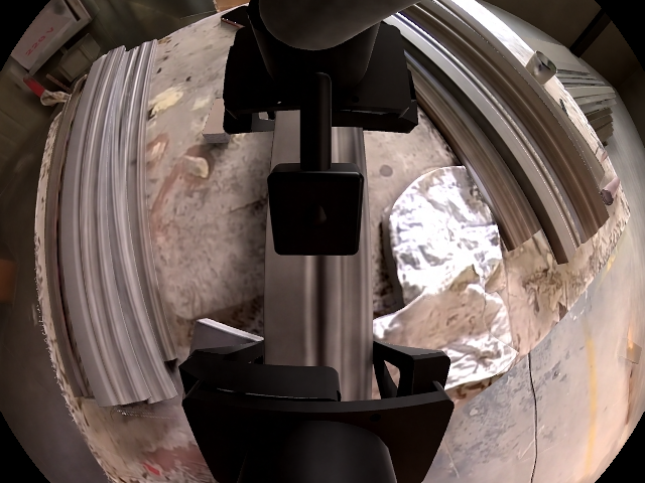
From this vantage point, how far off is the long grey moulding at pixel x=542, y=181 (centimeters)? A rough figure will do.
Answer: 22 centimeters or so.
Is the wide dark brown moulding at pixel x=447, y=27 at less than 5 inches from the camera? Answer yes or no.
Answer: no
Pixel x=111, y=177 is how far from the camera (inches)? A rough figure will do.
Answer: The camera is 9 inches from pixel x=111, y=177.
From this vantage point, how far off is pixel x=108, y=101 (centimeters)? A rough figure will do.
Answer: About 24 centimeters from the camera.
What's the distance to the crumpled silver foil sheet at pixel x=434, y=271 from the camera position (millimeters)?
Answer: Maybe 222 millimeters.
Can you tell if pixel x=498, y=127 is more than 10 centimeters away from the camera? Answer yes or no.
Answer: yes
